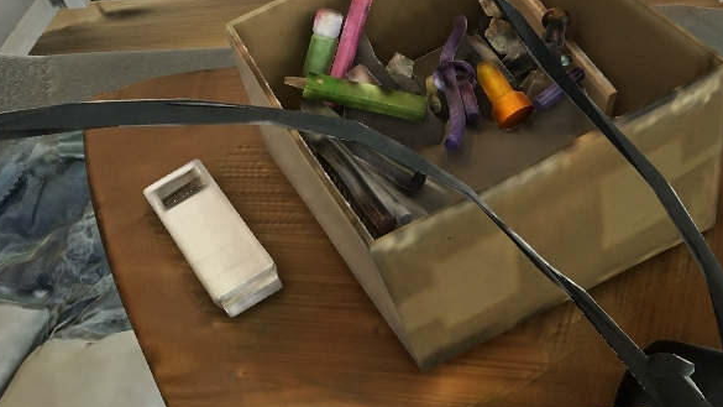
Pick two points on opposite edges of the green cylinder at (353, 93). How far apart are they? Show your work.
Real size: about 8.8 cm
Opposite edges: (284, 79), (426, 109)
Apparent size = sqrt((426 - 284)^2 + (109 - 79)^2) = 145 px
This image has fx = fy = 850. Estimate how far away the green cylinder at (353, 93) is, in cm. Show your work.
Distance = focal length * real size / apparent size = 850 * 8.8 / 145 = 51.6 cm
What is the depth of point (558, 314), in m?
0.47
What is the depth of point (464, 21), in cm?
57.8
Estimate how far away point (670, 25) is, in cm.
43.3
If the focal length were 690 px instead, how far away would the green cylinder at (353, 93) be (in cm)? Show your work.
Distance = focal length * real size / apparent size = 690 * 8.8 / 145 = 41.9 cm
